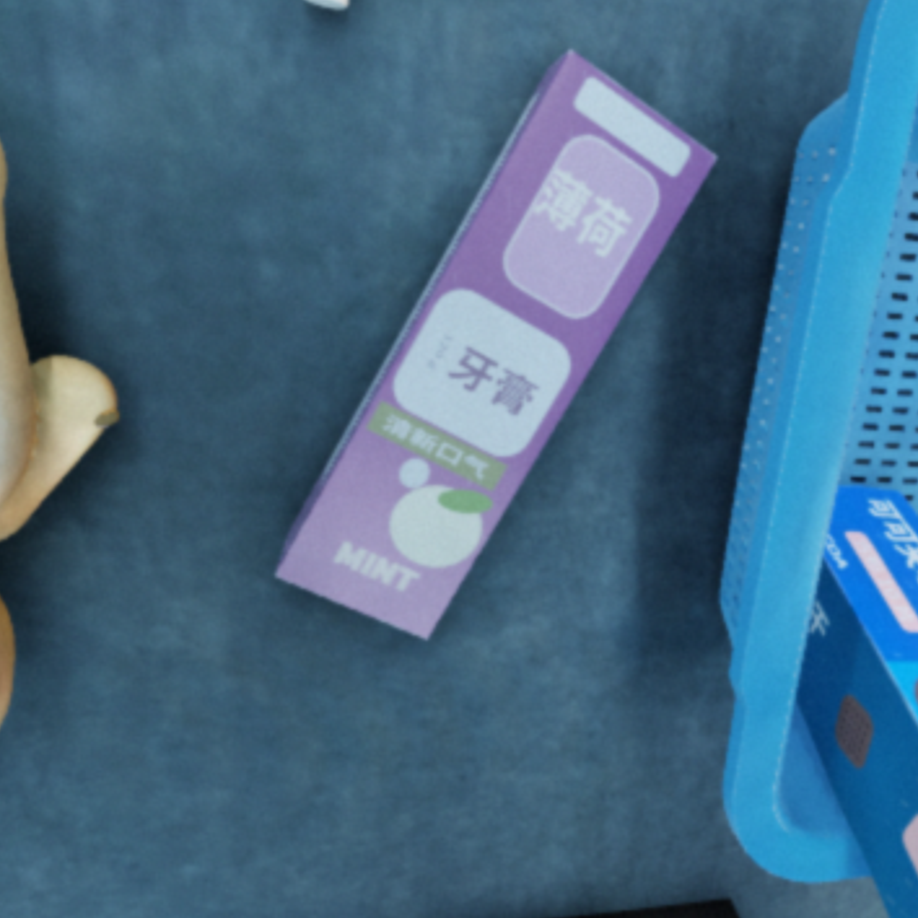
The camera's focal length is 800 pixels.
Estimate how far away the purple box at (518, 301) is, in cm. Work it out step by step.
Physical size ≈ 18.3 cm
Opposite edges: (338, 603), (640, 100)
Size in the image = √((640 - 338)² + (603 - 100)²) = 587 px
Distance from the camera = focal length · physical size / size in the image = 800 · 18.3 / 587 = 24.9 cm
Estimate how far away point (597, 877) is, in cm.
36.4
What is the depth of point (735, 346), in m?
0.304
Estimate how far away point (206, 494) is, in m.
0.278
